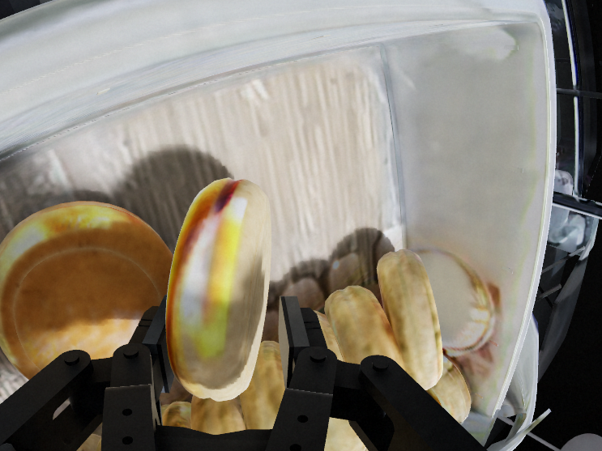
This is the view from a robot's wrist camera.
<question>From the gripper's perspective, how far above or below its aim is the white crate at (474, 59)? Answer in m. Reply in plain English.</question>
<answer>Moving 0.119 m up aligns it.</answer>
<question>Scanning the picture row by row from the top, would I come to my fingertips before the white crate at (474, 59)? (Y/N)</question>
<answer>N.</answer>
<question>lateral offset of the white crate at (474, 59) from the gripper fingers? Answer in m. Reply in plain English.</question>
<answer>It's 0.130 m to the right.</answer>
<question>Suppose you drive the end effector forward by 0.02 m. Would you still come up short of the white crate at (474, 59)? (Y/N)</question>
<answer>Y</answer>
